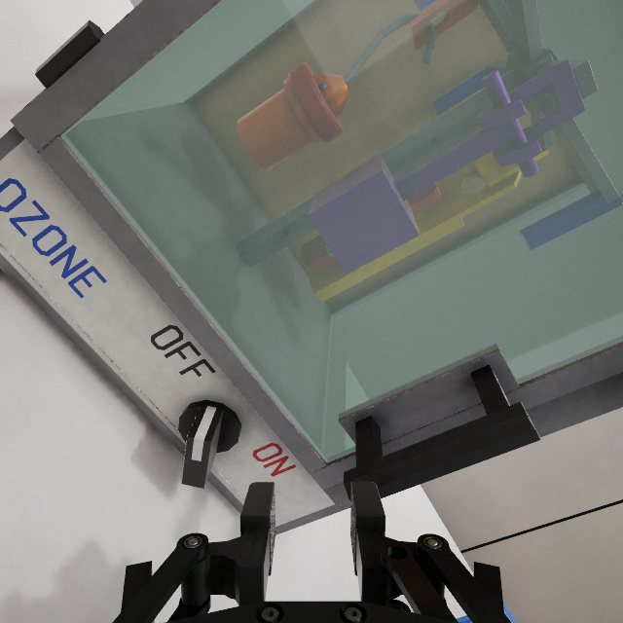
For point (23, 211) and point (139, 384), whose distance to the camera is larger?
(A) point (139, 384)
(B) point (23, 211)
(A) point (139, 384)
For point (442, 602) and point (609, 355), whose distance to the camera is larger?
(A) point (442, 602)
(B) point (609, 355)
(B) point (609, 355)
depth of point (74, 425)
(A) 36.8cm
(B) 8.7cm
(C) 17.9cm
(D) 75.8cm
(C) 17.9cm
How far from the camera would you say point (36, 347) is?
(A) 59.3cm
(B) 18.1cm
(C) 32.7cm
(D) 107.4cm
(B) 18.1cm
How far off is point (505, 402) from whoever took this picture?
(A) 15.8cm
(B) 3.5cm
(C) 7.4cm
(A) 15.8cm
